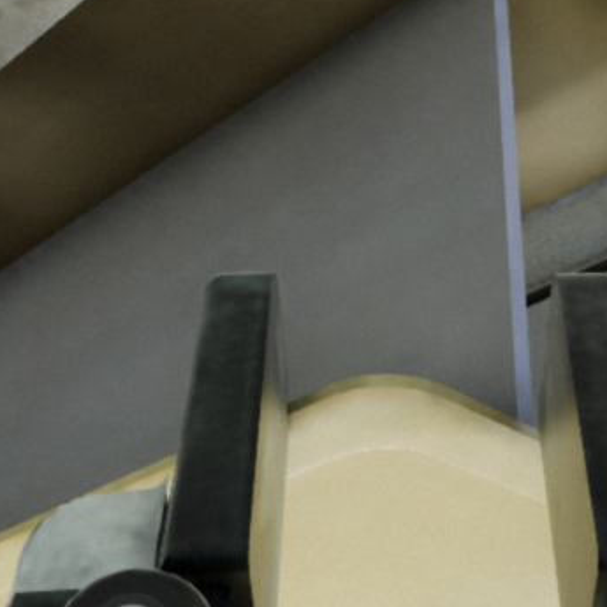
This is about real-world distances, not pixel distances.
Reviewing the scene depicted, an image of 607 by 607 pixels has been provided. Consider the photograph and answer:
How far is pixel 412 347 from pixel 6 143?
0.336 ft

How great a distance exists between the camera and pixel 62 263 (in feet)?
0.872

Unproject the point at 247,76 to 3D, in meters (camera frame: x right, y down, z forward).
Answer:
(-0.010, -0.038, 0.227)

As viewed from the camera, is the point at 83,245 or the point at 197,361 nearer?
the point at 197,361

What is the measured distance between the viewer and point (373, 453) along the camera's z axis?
0.150m

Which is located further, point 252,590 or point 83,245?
point 83,245

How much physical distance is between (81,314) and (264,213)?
0.171 feet

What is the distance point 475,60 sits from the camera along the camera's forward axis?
0.622 ft

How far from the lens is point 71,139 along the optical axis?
24.5cm

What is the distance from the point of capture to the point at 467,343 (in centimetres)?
17.1

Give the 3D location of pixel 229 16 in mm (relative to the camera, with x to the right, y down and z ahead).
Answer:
(-12, -46, 214)

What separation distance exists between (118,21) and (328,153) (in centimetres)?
4.1

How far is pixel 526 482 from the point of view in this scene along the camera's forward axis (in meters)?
0.152

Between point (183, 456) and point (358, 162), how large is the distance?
0.322 ft

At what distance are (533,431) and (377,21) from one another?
91mm

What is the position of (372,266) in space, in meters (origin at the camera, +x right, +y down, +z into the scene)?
(0.010, -0.005, 0.191)

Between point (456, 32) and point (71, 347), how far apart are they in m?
0.098

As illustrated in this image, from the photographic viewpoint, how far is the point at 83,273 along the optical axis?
0.257m

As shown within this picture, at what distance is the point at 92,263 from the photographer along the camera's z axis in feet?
0.840

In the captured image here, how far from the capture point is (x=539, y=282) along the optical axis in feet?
0.930
